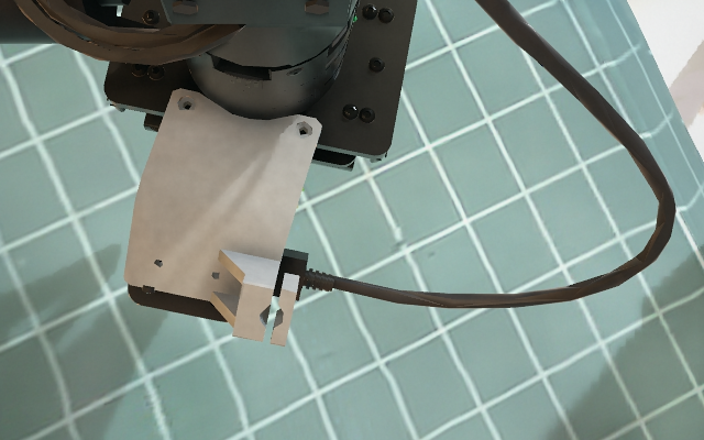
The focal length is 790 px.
### Let me know the depth of pixel (x=242, y=329).
Approximately 25.1cm.

### Let me know the depth of pixel (x=407, y=2).
Approximately 28.6cm.

### Let me know the depth of pixel (x=331, y=47).
Approximately 23.4cm.

### Let me know the depth of pixel (x=179, y=130).
Approximately 26.3cm.

### Let me know the depth of pixel (x=22, y=4).
Approximately 16.0cm.

### Let me know the depth of pixel (x=140, y=4).
Approximately 27.7cm.

### Estimate the real-world distance between pixel (x=140, y=4) and pixel (x=331, y=47).
Approximately 8.4cm.

